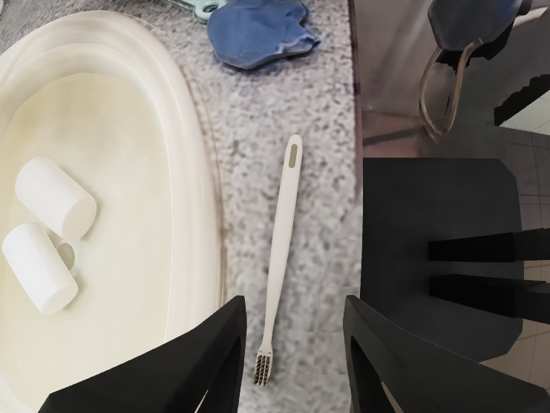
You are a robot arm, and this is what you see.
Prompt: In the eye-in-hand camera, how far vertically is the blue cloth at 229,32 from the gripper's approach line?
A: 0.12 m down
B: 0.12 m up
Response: B: 0.12 m up

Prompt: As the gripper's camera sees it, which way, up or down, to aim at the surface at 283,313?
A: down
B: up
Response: A: down

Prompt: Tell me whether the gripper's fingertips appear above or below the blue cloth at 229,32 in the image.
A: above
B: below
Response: B: below

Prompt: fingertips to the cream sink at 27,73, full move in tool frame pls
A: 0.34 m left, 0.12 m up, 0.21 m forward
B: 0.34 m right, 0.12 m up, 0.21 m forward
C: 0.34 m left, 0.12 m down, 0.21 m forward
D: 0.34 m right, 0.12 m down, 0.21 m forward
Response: A: 0.34 m left, 0.12 m up, 0.21 m forward

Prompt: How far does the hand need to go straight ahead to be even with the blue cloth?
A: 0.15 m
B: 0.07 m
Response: A: 0.15 m

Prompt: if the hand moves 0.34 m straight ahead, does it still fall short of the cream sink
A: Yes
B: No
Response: B: No

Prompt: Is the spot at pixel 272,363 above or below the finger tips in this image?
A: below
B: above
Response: A: below

